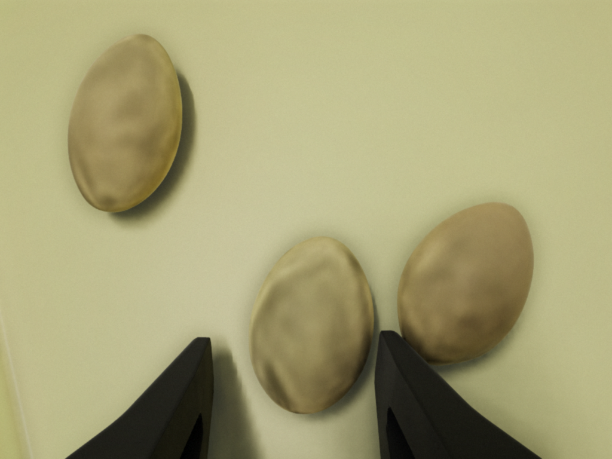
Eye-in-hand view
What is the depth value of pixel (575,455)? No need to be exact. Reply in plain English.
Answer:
The depth of pixel (575,455) is 4 in.
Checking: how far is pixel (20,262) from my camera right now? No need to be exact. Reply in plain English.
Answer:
The camera is separated from pixel (20,262) by 5 in.
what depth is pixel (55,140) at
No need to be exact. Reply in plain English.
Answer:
Relative to the camera, pixel (55,140) sits at a depth of 5 in.
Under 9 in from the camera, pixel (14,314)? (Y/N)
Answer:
Y.
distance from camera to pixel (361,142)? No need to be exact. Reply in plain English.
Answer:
Pixel (361,142) is at a depth of 5 in.
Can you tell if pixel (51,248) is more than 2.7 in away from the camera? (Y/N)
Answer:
Y.
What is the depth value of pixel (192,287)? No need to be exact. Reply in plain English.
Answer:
The camera sees pixel (192,287) at a depth of 5 in.
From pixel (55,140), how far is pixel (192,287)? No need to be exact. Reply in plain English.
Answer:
The actual distance between pixel (55,140) and pixel (192,287) is close to 2 in.
